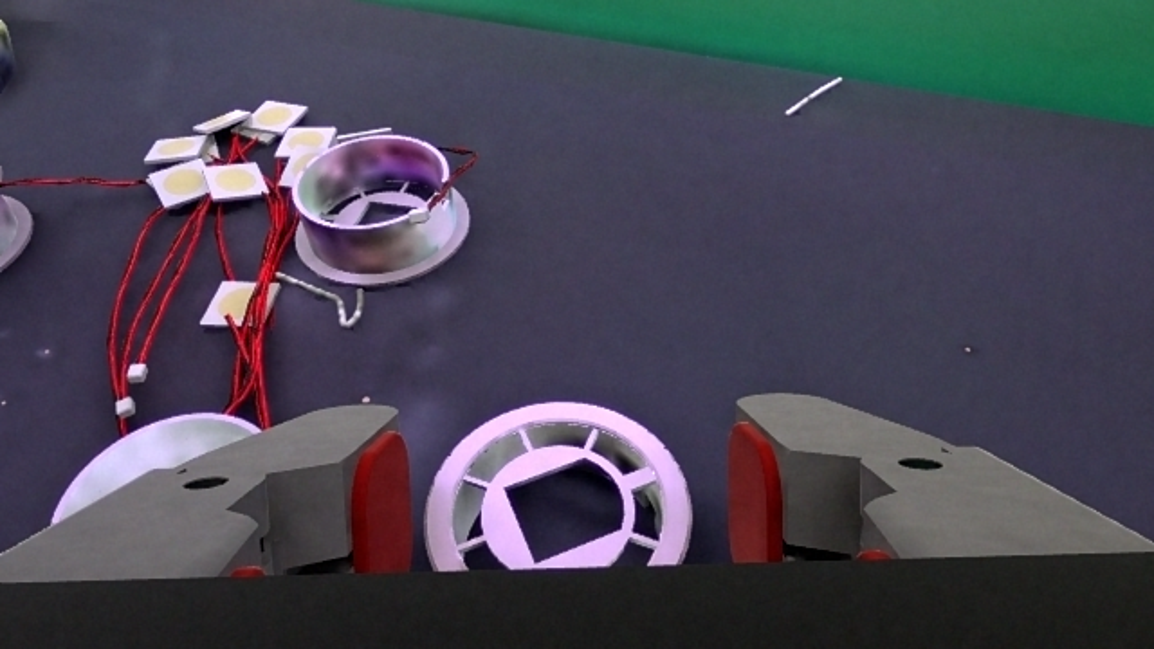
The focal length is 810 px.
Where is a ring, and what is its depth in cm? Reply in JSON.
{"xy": [630, 455], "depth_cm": 18.9}
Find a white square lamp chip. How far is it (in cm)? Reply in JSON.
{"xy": [260, 119], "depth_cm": 31.4}
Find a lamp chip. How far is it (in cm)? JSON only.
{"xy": [172, 184], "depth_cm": 28.5}
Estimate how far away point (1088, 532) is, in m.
0.09
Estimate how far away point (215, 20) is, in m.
0.39
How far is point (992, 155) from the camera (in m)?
0.29
